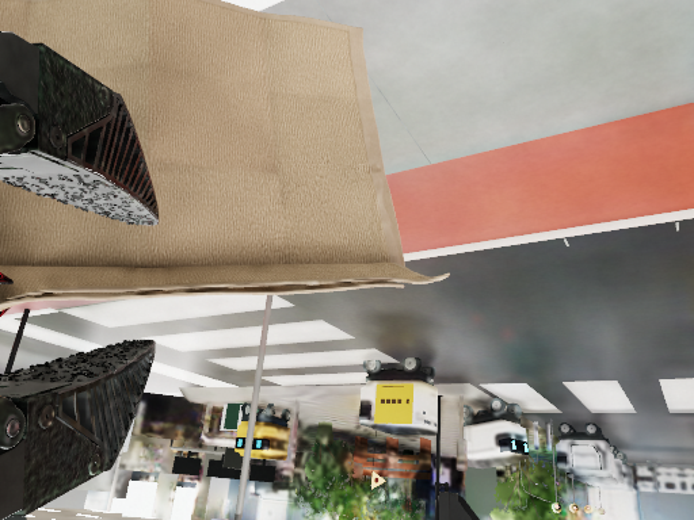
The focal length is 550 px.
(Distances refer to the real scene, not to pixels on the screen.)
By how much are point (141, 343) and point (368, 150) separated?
13.58 inches

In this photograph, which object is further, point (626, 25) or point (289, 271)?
point (626, 25)

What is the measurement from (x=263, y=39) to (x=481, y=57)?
1.457m

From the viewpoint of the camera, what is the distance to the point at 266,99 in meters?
0.487

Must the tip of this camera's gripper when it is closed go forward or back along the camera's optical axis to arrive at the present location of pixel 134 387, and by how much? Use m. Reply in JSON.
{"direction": "back", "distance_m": 0.029}

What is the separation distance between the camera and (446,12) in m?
1.643

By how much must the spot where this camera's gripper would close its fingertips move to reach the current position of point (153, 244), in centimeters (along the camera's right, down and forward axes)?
(-6.7, -1.9, 20.1)

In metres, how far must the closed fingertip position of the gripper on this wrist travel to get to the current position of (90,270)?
0.200

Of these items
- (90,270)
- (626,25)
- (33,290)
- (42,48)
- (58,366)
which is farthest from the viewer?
(626,25)

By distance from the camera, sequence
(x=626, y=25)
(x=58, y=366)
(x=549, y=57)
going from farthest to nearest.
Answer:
(x=549, y=57)
(x=626, y=25)
(x=58, y=366)

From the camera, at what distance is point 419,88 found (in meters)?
1.952

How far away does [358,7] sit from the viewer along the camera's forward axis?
64.94 inches

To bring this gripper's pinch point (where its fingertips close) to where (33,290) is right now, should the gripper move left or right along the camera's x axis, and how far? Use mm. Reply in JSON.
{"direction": "left", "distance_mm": 107}

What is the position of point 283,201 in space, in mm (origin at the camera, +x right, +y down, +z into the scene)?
(-51, -48, 451)

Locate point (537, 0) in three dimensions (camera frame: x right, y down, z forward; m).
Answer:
(0.543, -0.740, 1.579)

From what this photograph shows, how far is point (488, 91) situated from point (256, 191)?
5.530 ft

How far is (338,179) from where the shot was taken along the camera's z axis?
18.67 inches

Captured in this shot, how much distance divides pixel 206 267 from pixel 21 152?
285mm

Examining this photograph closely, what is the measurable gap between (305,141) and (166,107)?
11.7cm

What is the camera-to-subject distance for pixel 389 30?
1721mm

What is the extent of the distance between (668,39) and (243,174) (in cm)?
172.3

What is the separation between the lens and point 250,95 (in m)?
0.479

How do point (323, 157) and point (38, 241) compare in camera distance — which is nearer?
point (38, 241)

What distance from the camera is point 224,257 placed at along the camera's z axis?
1.361ft

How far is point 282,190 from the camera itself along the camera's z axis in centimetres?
45.5

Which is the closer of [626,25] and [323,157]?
[323,157]

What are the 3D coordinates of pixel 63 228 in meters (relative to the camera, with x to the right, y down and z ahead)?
(-0.201, -0.023, 0.391)
